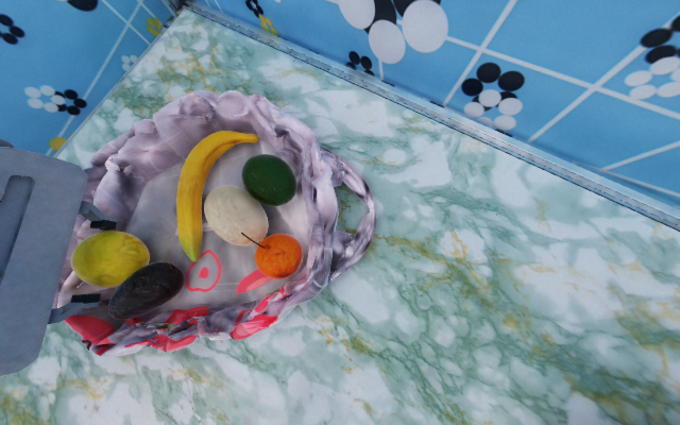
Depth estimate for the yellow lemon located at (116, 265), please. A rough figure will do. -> Around 27 cm.
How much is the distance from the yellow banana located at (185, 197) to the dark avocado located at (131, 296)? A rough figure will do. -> Around 13 cm.
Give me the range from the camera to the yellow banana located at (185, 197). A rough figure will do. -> Around 30 cm.
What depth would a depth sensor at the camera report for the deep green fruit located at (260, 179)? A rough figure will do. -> Around 26 cm.
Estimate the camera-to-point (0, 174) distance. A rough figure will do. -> Around 20 cm.
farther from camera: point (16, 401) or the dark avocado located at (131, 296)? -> Point (16, 401).
